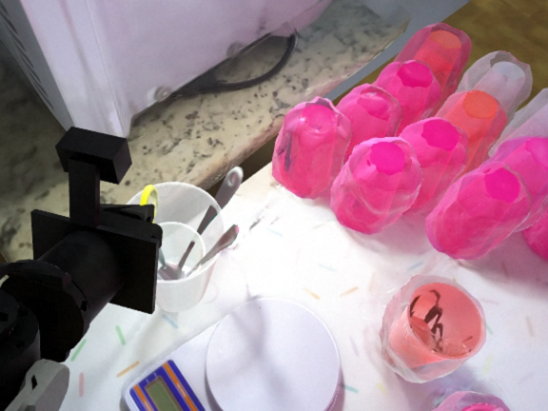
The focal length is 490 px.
Input: From the long utensil at pixel column 222, row 195, how far is the orange wrapped cup at pixel column 425, row 315? Measure in metres.
Output: 0.262 m
Input: Let me know whether pixel column 109, row 252 is farther from the camera than 0.65 m.
Output: no
Input: In this picture, how far from the camera is the orange wrapped cup at pixel column 425, row 315? Measure in metres.
Output: 0.549 m
Input: Let me check the distance from pixel column 470, row 316 to pixel column 336, row 359. Measure in metres.
Output: 0.143 m
Input: distance from camera to pixel column 210, row 357? Measure in metres.
Output: 0.513 m
